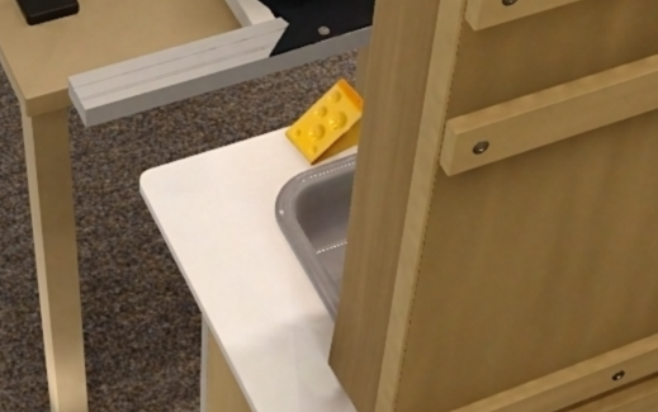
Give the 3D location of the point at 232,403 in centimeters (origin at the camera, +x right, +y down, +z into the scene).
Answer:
(-7.7, 15.7, 136.4)

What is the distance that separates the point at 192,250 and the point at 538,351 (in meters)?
0.259

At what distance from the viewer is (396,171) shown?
91.2 cm

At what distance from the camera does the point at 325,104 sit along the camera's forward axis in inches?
48.25

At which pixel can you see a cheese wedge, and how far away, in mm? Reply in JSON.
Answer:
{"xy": [322, 136], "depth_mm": 1219}

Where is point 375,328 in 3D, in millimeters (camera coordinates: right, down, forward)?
(28, 73, 1018)

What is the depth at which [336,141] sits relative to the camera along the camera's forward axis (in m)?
1.213

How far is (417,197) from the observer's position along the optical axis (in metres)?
0.872

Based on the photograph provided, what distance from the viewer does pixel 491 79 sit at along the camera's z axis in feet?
2.657

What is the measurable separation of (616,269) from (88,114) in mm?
446

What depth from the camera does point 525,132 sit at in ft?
2.749

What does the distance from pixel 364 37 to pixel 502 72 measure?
53.8 cm

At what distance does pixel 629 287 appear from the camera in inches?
40.58

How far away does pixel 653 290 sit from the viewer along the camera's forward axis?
1049 mm
